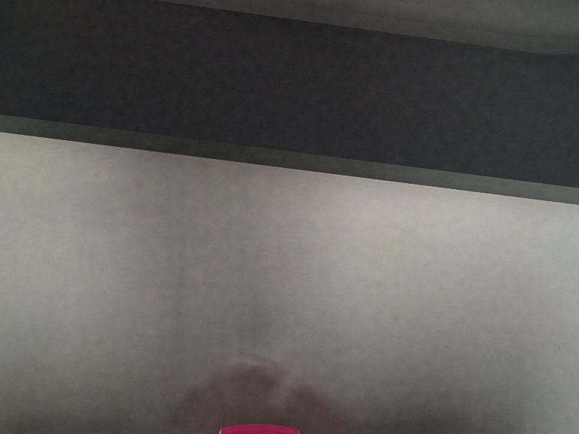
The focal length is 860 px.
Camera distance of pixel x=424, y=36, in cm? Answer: Depth: 10.5 centimetres.
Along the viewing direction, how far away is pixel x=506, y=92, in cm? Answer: Approximately 9.5 centimetres.
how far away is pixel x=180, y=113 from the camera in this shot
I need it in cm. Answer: It's 8.0 centimetres away.
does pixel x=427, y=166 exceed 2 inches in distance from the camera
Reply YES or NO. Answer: YES.
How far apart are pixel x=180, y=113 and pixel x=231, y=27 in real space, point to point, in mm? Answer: 23 millimetres or so.
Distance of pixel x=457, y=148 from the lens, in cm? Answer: Pixel x=457, y=148 sits about 8.2 centimetres away.
